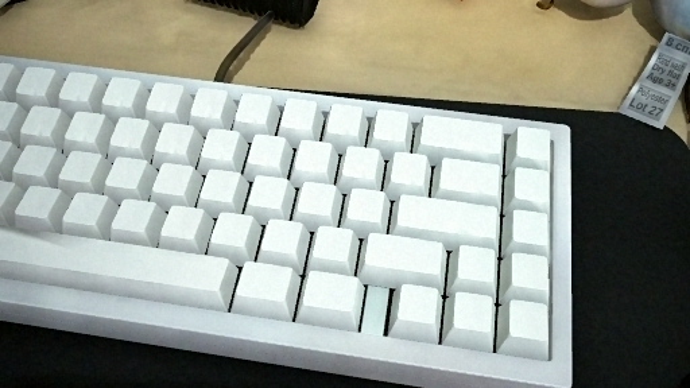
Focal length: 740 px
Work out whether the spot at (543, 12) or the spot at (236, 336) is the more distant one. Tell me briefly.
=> It's the spot at (543, 12).
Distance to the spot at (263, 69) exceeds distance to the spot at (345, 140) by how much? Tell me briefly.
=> The spot at (263, 69) is 8.9 centimeters farther back.
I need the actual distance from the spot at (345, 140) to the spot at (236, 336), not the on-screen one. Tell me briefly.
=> Approximately 9.1 centimeters.
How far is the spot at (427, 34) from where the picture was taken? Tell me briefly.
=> Its depth is about 41.4 centimeters.
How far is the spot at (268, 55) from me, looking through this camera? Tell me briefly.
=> Around 39.8 centimeters.
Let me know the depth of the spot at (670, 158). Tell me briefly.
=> About 34.9 centimeters.
